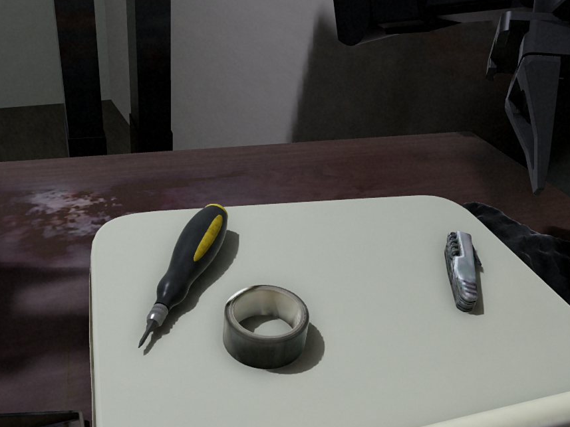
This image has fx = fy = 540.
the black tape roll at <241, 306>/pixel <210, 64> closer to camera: the black tape roll at <241, 306>
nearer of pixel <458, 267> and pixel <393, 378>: pixel <393, 378>
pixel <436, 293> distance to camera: 308 mm
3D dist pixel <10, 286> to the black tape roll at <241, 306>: 156 mm
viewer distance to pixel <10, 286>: 329 mm
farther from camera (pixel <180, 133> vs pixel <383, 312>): pixel <180, 133>
